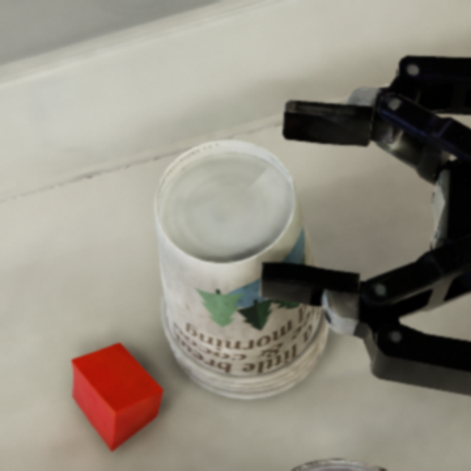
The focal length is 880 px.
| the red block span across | 4cm |
